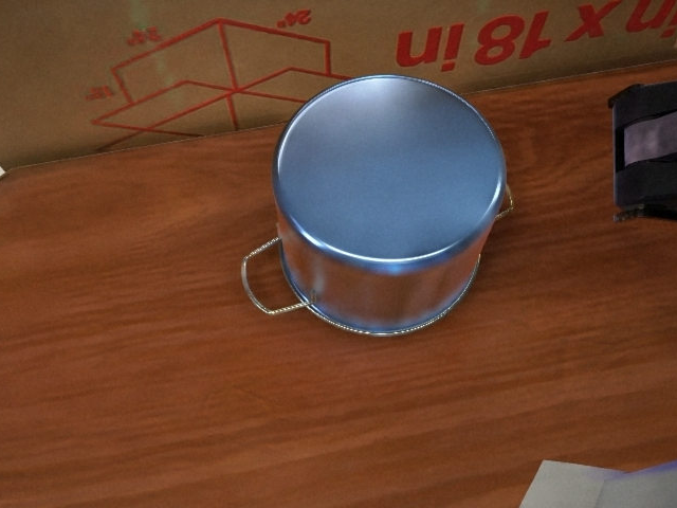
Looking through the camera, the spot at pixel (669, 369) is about 25.7 centimetres away.
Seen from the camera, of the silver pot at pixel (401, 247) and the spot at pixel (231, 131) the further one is the spot at pixel (231, 131).
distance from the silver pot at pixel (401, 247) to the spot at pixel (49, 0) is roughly 17.1 centimetres
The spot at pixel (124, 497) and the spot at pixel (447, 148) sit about 19.1 centimetres from each other.
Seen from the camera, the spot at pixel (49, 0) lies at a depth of 23.3 centimetres.
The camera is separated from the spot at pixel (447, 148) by 22.4 centimetres.
